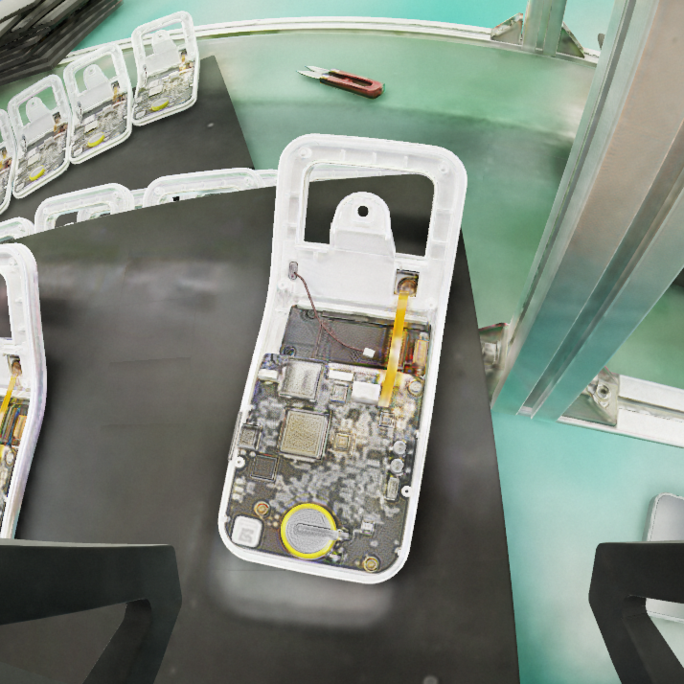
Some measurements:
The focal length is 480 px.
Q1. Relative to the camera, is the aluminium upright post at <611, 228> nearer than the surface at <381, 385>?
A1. Yes

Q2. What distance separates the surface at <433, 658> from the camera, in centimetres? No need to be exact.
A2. Approximately 15 centimetres

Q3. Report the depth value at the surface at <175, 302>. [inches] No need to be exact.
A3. Approximately 9 inches

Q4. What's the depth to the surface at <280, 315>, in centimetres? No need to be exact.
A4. Approximately 21 centimetres

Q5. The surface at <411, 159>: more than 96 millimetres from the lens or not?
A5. Yes

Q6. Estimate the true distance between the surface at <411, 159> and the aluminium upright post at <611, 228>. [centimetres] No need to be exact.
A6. Approximately 9 centimetres

